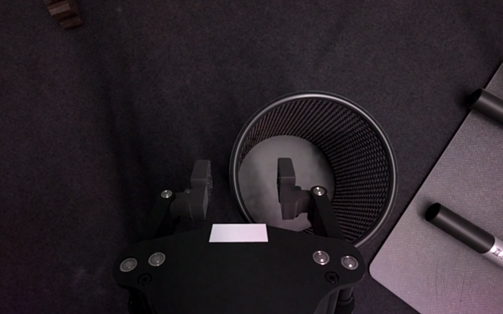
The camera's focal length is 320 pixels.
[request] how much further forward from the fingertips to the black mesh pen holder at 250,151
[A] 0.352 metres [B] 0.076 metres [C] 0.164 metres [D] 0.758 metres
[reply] [B] 0.076 metres
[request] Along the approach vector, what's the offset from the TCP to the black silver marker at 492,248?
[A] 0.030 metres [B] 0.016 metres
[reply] [B] 0.016 metres
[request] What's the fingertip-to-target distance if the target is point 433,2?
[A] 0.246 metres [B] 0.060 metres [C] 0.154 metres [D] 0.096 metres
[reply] [A] 0.246 metres
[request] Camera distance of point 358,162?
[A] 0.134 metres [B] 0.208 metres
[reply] [B] 0.208 metres
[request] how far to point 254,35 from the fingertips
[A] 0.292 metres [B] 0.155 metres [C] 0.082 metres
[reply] [B] 0.155 metres
